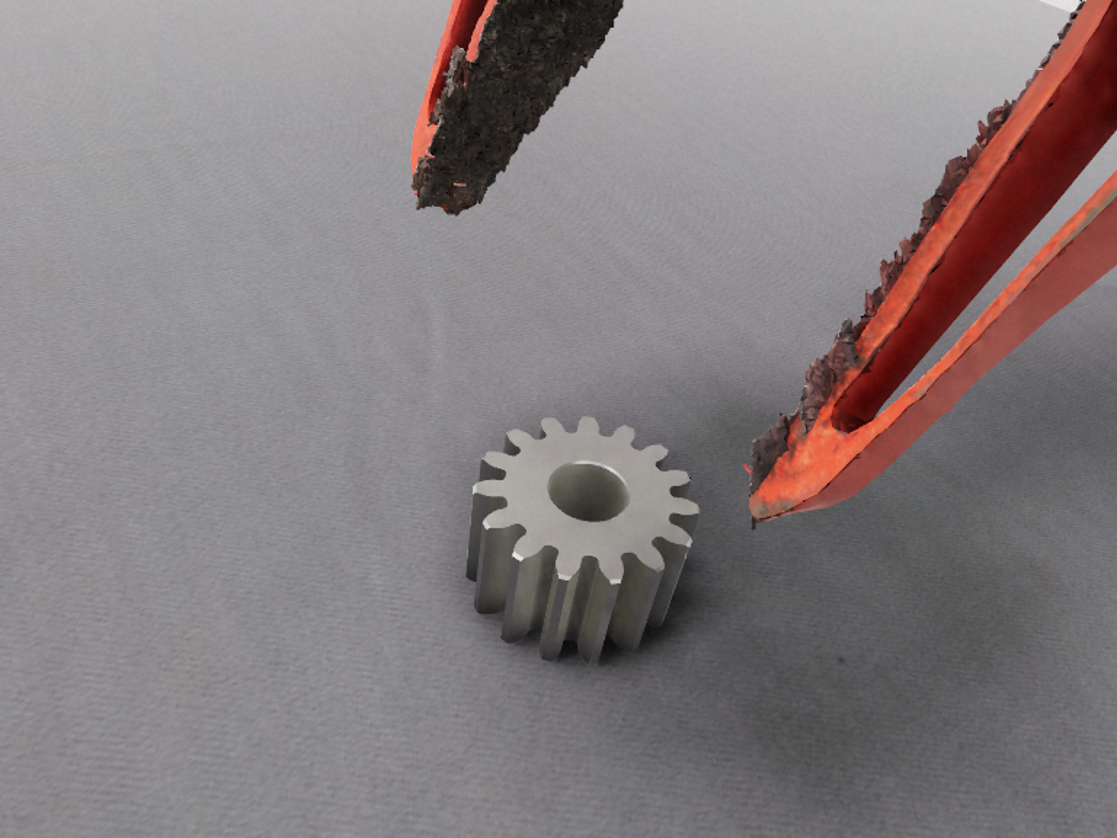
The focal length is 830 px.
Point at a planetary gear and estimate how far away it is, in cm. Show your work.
Pixel: (621, 524)
Edges: (542, 658), (604, 436)
Size in pixels = √((604 - 542)² + (658 - 436)²) = 230 px
Actual size ≈ 4.4 cm
Depth = focal length · actual size / size in pixels = 830 · 4.4 / 230 = 15.9 cm
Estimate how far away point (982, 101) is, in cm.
48.7
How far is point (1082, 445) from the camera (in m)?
0.24
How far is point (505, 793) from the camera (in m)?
0.13
